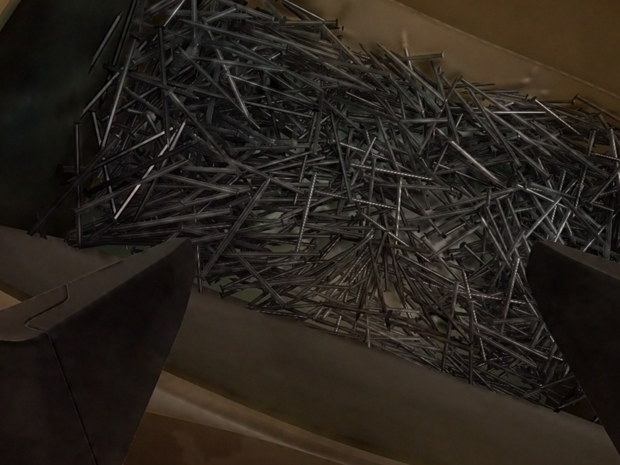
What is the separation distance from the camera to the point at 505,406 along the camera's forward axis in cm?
27.7

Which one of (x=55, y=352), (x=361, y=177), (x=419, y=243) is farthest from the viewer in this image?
(x=419, y=243)

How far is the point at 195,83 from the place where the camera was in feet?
0.89

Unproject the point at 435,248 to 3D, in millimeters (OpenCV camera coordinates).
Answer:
(106, 14, 351)

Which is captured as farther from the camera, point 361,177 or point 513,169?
point 513,169

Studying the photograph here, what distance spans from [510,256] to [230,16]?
0.27 metres

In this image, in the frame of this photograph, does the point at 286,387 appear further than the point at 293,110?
No

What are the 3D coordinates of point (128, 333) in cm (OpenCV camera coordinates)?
(-3.4, 1.9, 7.7)

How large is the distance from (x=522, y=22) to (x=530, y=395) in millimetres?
279

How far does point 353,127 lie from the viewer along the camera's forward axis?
322 millimetres

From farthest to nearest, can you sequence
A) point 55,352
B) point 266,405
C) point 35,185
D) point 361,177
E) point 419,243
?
point 419,243 > point 361,177 > point 35,185 > point 266,405 > point 55,352

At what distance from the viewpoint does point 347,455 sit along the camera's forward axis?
150 mm

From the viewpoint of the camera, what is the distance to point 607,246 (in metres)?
0.33

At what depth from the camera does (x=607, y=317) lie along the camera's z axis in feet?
0.26

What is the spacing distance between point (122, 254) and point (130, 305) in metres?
0.25

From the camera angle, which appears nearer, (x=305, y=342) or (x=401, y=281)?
(x=305, y=342)

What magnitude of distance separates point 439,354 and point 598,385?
275 millimetres

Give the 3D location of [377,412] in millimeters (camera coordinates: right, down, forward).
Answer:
(31, 82, 187)

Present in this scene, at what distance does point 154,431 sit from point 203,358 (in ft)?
0.63

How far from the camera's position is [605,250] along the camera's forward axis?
12.78 inches

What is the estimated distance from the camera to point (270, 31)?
0.31 meters

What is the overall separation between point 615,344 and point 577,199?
30.3 cm

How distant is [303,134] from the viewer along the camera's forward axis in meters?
0.32
